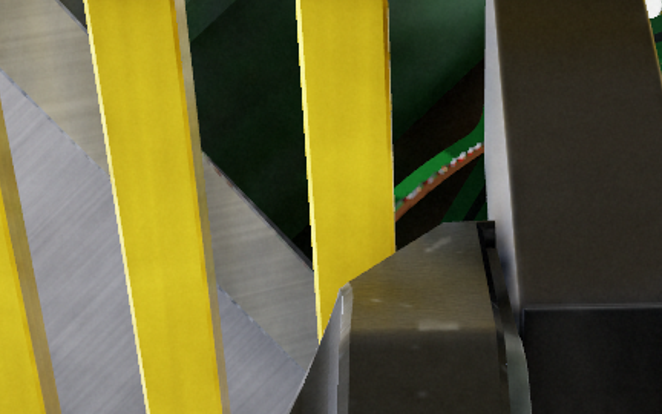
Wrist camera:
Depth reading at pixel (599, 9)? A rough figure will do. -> 10 cm
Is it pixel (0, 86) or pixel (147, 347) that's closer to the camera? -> Pixel (147, 347)
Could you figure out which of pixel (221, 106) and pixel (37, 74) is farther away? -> Pixel (221, 106)
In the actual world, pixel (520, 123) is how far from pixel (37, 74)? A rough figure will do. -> 7 cm
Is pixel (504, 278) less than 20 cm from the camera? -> Yes
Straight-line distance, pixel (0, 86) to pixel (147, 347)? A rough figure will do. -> 15 cm
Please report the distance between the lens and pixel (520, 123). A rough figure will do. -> 9 cm
